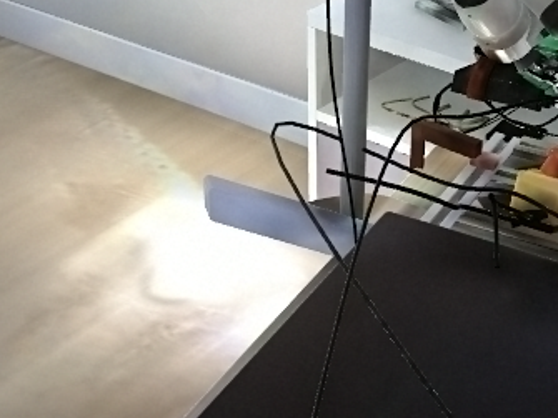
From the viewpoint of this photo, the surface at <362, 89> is 1.36 m away.
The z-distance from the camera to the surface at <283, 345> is 1.19 m.
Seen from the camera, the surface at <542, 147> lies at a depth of 1.57 m.
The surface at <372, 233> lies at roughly 1.35 m from the camera.
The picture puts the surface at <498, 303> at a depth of 1.24 m.
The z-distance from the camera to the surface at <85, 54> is 3.54 m.
